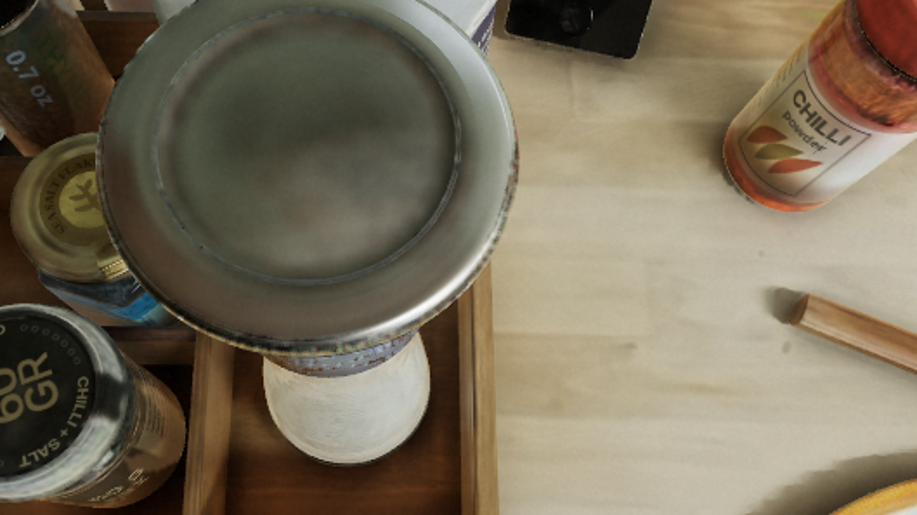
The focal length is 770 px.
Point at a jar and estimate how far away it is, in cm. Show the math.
Location: (841, 123)
Edge pixels: (781, 64), (887, 158)
Size in pixels = √((887 − 781)² + (158 − 64)²) = 142 px
Real size ≈ 5.2 cm
Distance = focal length × real size / size in pixels = 770 × 5.2 / 142 = 28.2 cm
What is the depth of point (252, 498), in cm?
28.5
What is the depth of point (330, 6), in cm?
12.2
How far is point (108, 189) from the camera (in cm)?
11.3
